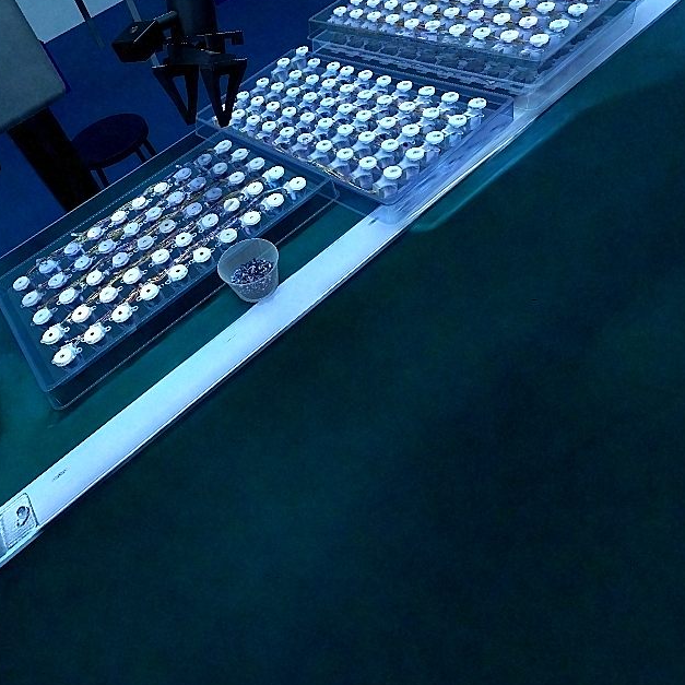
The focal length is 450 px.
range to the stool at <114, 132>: 141.3 cm.
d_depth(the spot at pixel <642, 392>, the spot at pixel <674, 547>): 6.3 cm.
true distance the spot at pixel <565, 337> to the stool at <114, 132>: 156.0 cm.
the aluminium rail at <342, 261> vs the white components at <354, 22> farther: The white components.
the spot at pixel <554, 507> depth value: 38.7 cm.
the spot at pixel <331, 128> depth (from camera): 67.1 cm.
